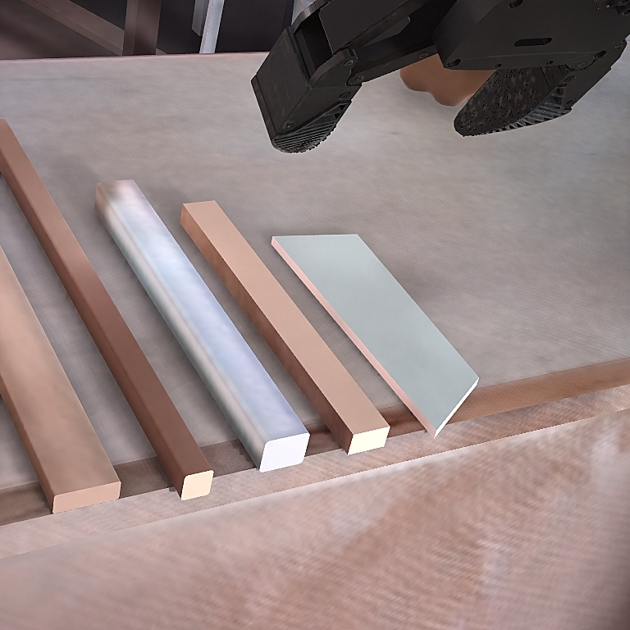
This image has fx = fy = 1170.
Query: Now determine: the wooden stick at (37,417) or the short lath at (239,279), which is farther from the camera?
Result: the short lath
Query: What is the distance between the wooden stick at (37,417) and point (414,180), measured point to point, in millimetres?
Result: 330 millimetres
Query: Depth reading at the white stick at (172,292), in millimetres?
Result: 550 millimetres
Query: the camera and point (376,500) less than 1100 millimetres apart?
Result: yes
Query: Is it the case that point (414,180) is closer to the camera than the pale flat panel at (367,317)?
Result: no
Query: What is the distance between the white stick at (172,292) and the pale flat panel at (367,317), measured point to point, in millimetres?
Result: 102 millimetres
Query: Camera-to-point (614,93) range, in millimetres?
Result: 903 millimetres
